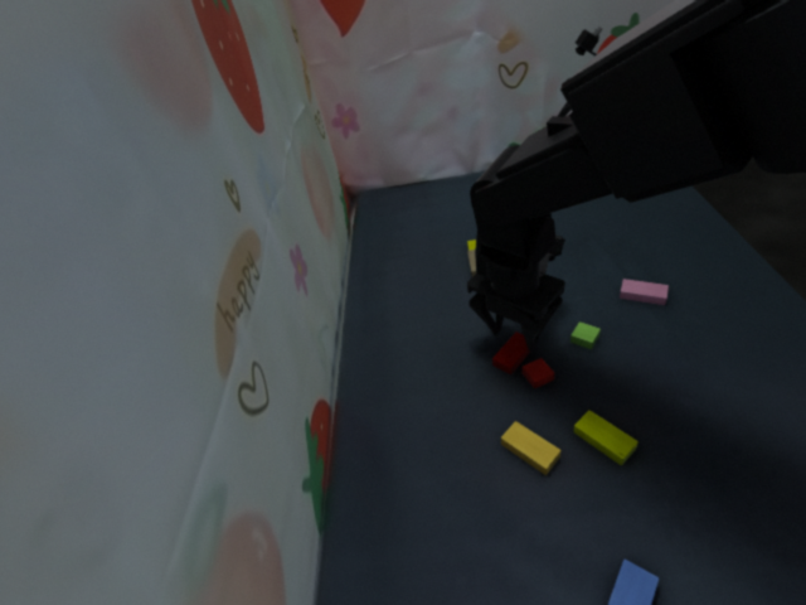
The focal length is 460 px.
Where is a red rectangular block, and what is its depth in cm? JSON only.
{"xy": [506, 357], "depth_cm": 63.1}
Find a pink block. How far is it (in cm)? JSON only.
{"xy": [645, 294], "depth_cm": 67.5}
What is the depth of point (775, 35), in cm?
21.8
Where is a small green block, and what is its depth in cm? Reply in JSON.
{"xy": [583, 339], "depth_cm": 63.3}
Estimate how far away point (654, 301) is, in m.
0.676
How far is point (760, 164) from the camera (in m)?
0.275
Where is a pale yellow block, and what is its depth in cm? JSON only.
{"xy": [537, 456], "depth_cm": 51.8}
